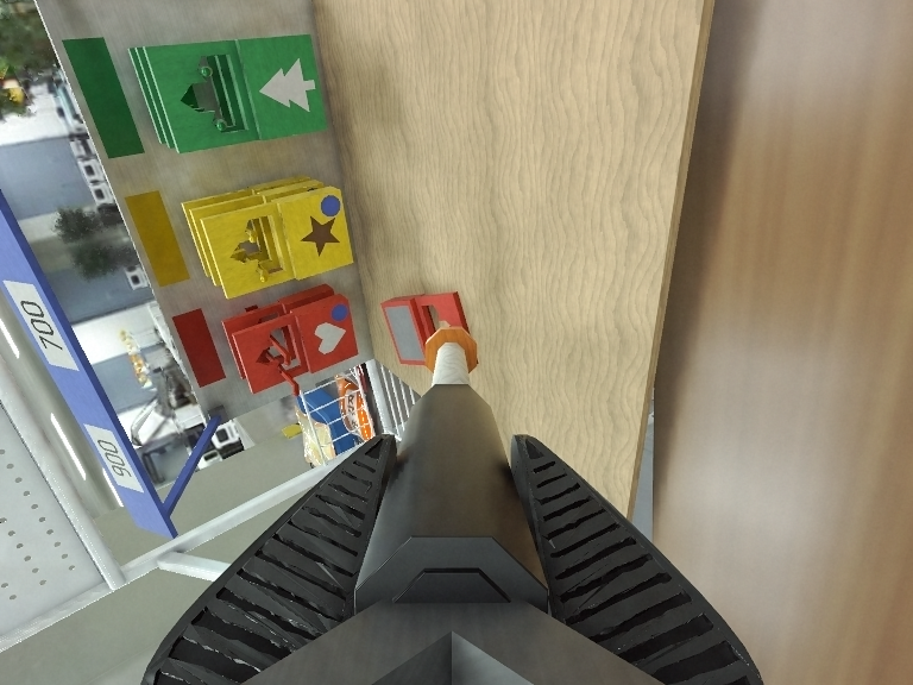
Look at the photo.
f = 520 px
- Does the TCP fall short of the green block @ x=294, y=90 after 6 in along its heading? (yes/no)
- yes
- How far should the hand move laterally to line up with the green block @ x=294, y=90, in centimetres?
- The horizontal offset in the image from the tool tip to the green block @ x=294, y=90 is 11.8 cm left.
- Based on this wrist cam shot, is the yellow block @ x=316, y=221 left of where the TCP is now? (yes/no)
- yes
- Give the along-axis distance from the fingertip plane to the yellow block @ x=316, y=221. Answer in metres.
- The axial distance from the jaws to the yellow block @ x=316, y=221 is 0.310 m.
